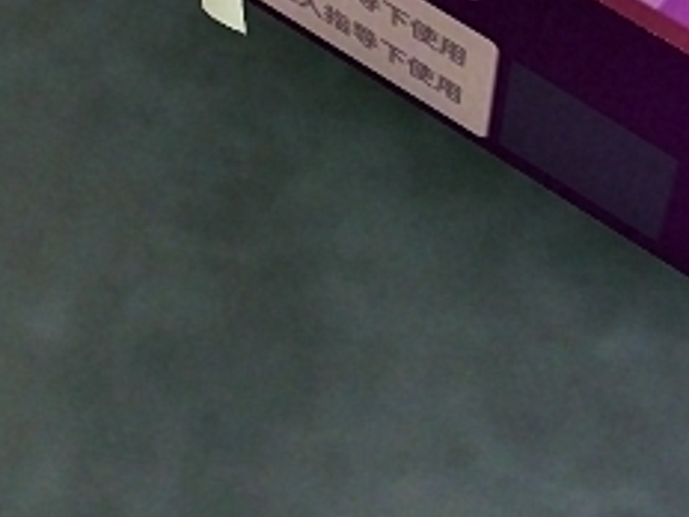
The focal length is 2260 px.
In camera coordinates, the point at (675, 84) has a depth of 0.236 m.
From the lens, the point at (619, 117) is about 0.247 m away.
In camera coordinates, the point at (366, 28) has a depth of 0.267 m.
